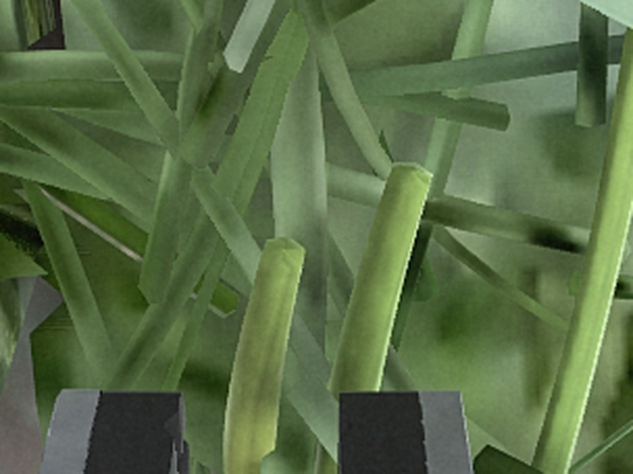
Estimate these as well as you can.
Q: distance camera the loose green leaf at 609,252
Options: 79 mm | 169 mm
A: 169 mm
Q: How far off is the point at 161,102 from the loose green leaf at 609,252?
Options: 29 mm | 62 mm
A: 62 mm
Q: Length of the straight line joining the point at 198,348 and the point at 567,194?
Options: 29 mm | 59 mm | 120 mm | 14 mm
A: 59 mm
Q: Depth estimate for the point at 317,61, please.
Options: 251 mm | 165 mm
A: 165 mm
Q: Depth of the point at 407,450 from the viewer?
Options: 139 mm | 69 mm | 35 mm
A: 139 mm
